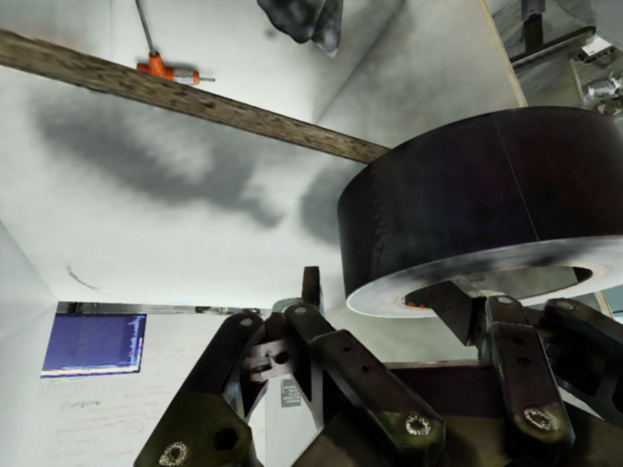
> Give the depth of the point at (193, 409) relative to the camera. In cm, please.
7.9
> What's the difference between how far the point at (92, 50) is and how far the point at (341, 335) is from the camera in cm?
20.5
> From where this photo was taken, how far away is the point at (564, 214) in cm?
9.8
